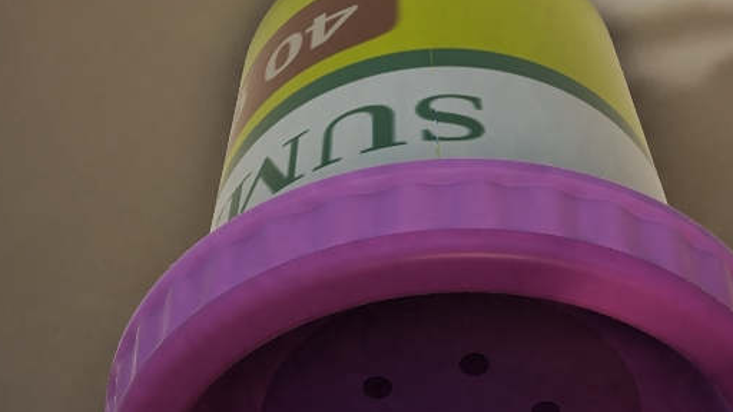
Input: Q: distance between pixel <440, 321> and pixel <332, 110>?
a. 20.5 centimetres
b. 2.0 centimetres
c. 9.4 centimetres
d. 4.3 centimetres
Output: b
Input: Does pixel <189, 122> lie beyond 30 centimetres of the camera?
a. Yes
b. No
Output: b
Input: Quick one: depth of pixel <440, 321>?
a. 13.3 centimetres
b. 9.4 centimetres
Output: b
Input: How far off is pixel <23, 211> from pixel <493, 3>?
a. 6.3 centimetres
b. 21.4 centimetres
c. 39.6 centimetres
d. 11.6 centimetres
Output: a
